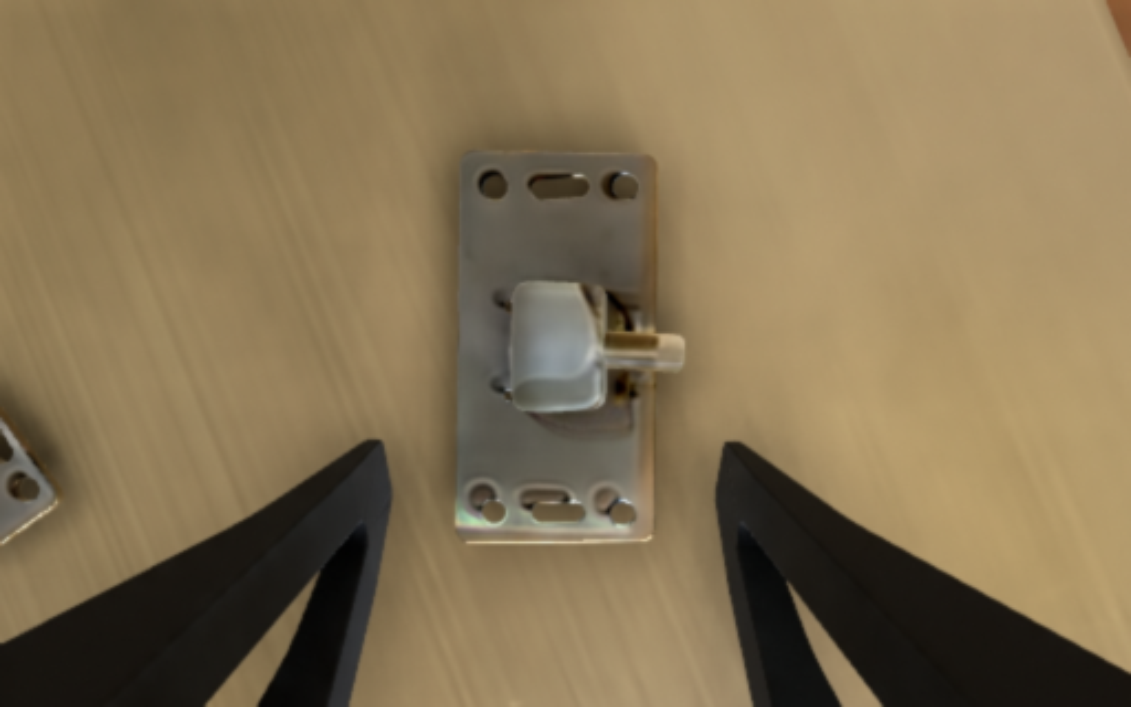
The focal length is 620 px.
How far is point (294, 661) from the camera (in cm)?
9.2
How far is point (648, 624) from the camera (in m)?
0.128
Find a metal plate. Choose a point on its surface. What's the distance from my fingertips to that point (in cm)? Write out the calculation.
Where the fingertips would meet: at (553, 467), depth ≈ 11.5 cm
Metal plate: at (601, 396), depth ≈ 11.4 cm
Forward = object depth − fingertip depth = 11.4 − 11.5 = -0.1 cm
Right of the fingertips ≈ 0.9 cm
Down from the fingertips ≈ -1.3 cm
Distance = √(forward² + right² + down²) = √((-0.1)² + 0.9² + (-1.3)²) = 1.6 cm
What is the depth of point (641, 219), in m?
0.123
